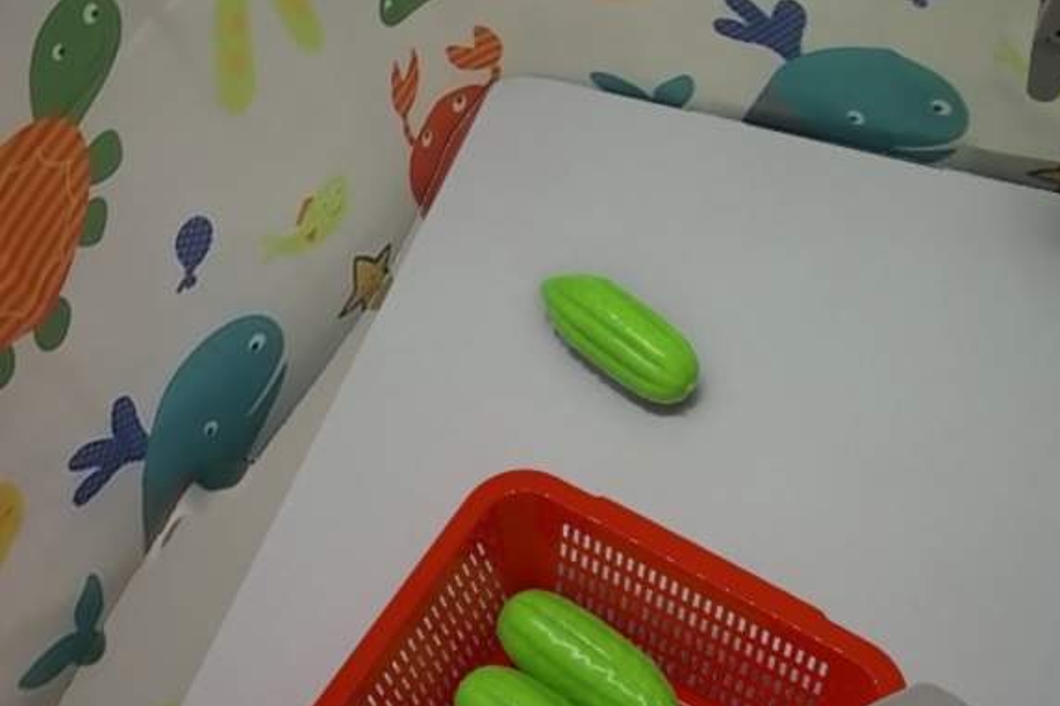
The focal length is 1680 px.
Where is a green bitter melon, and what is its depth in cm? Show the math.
Pixel: (660, 375)
Endpoints: (595, 365), (642, 302)
Span in the image = √((642 - 595)² + (365 - 302)²) = 79 px
True span ≈ 5.0 cm
Distance from the camera = focal length × true span / span in the image = 1680 × 5.0 / 79 = 106.3 cm
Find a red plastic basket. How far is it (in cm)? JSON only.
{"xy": [514, 504], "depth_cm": 92.6}
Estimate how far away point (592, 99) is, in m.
1.230
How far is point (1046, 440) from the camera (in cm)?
105.1
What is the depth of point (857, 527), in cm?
102.1
